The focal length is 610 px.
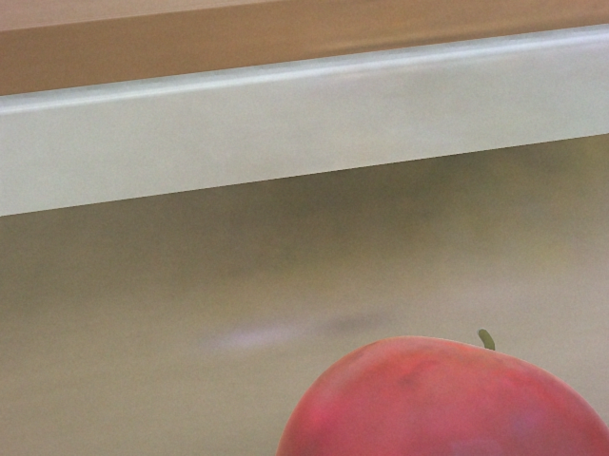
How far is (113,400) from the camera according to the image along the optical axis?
338 millimetres

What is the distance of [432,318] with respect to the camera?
36.4 centimetres

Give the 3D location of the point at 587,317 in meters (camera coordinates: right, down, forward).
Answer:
(0.169, 0.054, 0.364)

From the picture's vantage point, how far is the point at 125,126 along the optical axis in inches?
9.68

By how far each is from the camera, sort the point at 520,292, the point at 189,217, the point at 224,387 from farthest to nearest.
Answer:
the point at 189,217, the point at 520,292, the point at 224,387

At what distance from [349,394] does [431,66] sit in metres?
0.164

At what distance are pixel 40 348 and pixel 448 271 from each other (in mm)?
249

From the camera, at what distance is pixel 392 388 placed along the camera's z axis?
0.118 m

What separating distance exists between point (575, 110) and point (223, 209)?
22.5 centimetres

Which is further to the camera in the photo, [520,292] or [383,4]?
[520,292]

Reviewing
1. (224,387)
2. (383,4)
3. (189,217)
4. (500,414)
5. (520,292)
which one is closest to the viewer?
(500,414)

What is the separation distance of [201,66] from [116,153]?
0.181 ft

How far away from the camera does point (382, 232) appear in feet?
1.310

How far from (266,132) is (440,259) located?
17.3 centimetres

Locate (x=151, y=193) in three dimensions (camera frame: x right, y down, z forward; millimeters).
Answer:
(-70, -16, 282)

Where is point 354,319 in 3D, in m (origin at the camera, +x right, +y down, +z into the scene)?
(0.030, 0.055, 0.364)

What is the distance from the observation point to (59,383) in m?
0.344

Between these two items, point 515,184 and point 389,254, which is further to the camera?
point 515,184

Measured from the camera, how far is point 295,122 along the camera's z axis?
26.0 cm

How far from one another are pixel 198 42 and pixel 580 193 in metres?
0.301

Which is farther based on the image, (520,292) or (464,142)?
(520,292)

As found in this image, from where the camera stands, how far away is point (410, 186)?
42.0cm

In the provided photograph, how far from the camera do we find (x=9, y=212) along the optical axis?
0.276m
